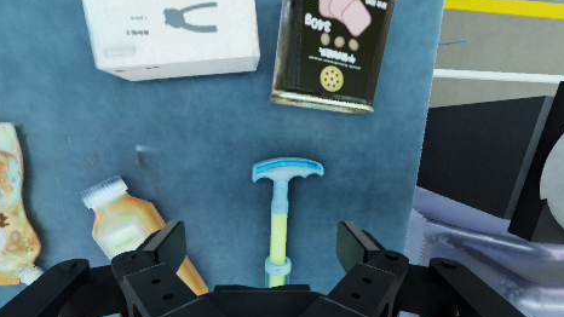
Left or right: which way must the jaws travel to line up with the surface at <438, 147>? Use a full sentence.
From the hand's current position, the surface at <438, 147> is to the right.
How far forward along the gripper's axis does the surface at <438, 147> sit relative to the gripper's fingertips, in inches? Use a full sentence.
The remaining forward travel before the fingers are even with the surface at <438, 147> is 11.3in.
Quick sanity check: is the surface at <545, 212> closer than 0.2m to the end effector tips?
no
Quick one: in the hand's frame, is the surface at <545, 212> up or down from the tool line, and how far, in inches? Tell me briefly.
The gripper should go 1.2in down.
